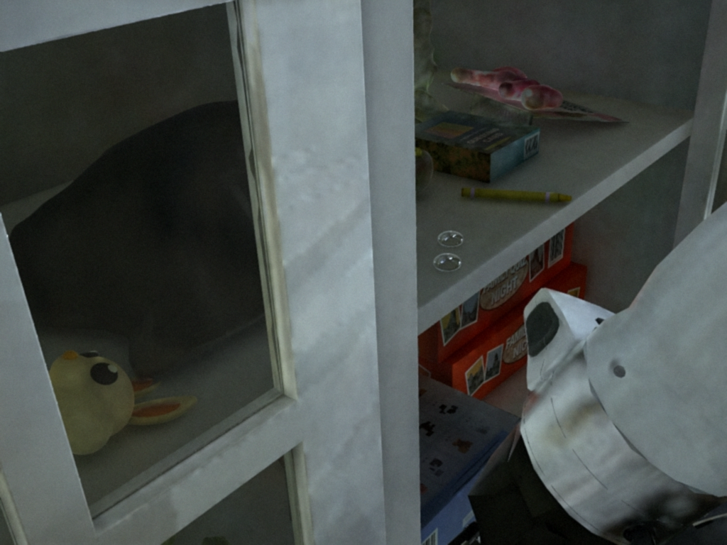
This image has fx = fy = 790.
Which is nearer in depth, the yellow crayon near (505, 194) or the spot at pixel (329, 265)? Use a full sentence. Depth-wise, of the yellow crayon near (505, 194) and the spot at pixel (329, 265), the nearer is the spot at pixel (329, 265).
The card game box near (457, 147) closer than the glass drop near (449, 259)? no
Measure the straight-line distance from the card game box near (457, 147) to the glass drop near (449, 259). Give it in cm. Use a full sentence. Measured point to point, the card game box near (457, 147) and the glass drop near (449, 259) are 17.2 cm apart.
Work out how far the spot at pixel (576, 523) is from the yellow crayon near (505, 194). Give it in cm. Use a full sentence. The distance from the spot at pixel (576, 523) to the yellow crayon near (505, 194) is 35.4 cm.
depth of the spot at pixel (368, 279)
Give it in cm. Use a full sentence. From the viewpoint of this photo, the spot at pixel (368, 279) is 39.3 cm away.
Based on this photo, what's the distance between the spot at pixel (368, 279) and the spot at pixel (5, 262) in cm? Use a full sentence. Measured in 3D, the distance from the spot at pixel (368, 279) to the spot at pixel (5, 262) is 18.6 cm.
distance from camera to the spot at pixel (507, 162) in cm? Use a full sentence. The estimated depth of the spot at pixel (507, 162) from the camera is 69.8 cm.
